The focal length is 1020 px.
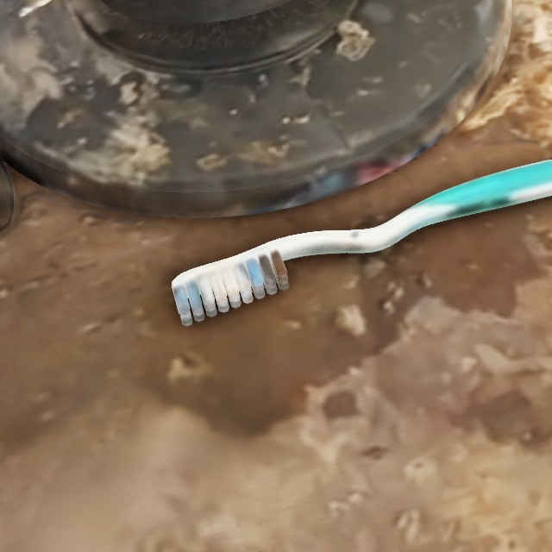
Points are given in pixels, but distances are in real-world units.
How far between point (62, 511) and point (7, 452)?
29 millimetres

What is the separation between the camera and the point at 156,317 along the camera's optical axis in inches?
13.55

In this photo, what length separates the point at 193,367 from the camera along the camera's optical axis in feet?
1.08

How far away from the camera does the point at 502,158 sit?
0.38 meters

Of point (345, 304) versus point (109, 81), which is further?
point (109, 81)

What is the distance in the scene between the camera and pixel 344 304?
1.120ft

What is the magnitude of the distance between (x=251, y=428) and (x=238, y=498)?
0.078 feet

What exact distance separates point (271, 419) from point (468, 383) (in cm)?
6.3

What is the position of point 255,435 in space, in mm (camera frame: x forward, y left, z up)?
(313, 6, -49)

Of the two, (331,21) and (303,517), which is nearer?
(303,517)

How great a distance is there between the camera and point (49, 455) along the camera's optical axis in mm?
315

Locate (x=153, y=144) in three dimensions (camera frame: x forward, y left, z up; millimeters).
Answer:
(371, 45, 48)

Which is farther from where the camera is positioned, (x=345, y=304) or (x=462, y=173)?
(x=462, y=173)

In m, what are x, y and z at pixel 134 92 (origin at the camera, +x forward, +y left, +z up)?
(0.388, 0.054, 0.070)

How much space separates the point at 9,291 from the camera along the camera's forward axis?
357 mm

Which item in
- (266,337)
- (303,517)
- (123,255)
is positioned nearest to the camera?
(303,517)

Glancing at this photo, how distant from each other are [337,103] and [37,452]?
16.4 cm

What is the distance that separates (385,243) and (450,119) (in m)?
0.07

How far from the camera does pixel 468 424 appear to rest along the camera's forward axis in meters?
0.31

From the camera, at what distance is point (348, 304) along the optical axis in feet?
1.12

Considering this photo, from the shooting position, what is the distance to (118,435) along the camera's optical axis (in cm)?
31.7

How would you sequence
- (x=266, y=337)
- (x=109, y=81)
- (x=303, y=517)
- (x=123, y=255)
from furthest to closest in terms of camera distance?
(x=109, y=81) → (x=123, y=255) → (x=266, y=337) → (x=303, y=517)
